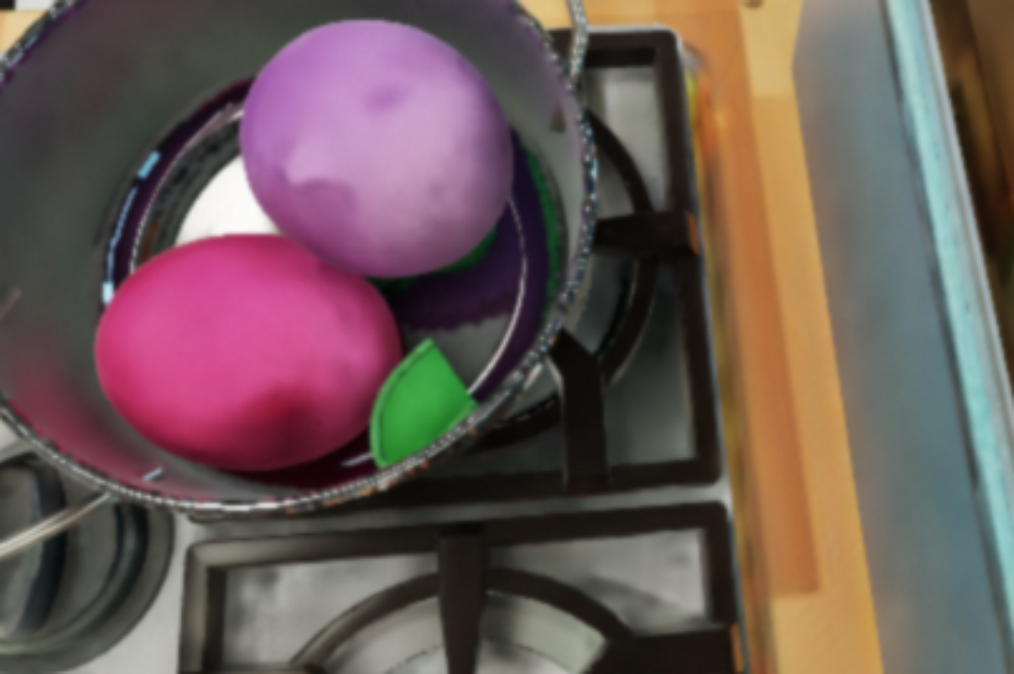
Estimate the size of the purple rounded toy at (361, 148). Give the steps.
True size ≈ 6.1 cm
Endpoints: (241, 148), (512, 148)
Size in the image = 512 - 241 = 271 px
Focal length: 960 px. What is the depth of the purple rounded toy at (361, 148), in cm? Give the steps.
Distance from the camera = focal length * true size / size in the image = 960 * 6.1 / 271 = 21.6 cm
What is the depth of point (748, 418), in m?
0.287
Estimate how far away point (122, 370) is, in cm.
20.4
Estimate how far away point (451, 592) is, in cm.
23.3
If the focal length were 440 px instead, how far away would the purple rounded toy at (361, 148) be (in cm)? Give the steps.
Distance from the camera = focal length * true size / size in the image = 440 * 6.1 / 271 = 9.9 cm
